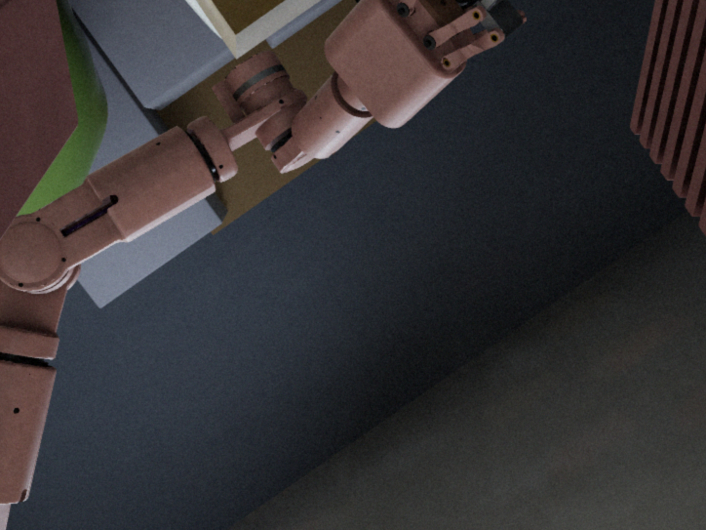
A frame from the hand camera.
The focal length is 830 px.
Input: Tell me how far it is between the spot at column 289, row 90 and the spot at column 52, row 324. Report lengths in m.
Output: About 0.304 metres, straight-line.
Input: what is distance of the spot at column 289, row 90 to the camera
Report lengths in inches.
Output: Its depth is about 29.5 inches.
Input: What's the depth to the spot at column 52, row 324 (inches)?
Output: Roughly 29.6 inches from the viewpoint.
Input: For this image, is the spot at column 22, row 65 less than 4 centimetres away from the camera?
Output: No
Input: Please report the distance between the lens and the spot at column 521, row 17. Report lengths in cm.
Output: Looks like 53.8 centimetres.
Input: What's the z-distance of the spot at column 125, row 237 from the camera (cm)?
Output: The spot at column 125, row 237 sits about 71.5 centimetres away.
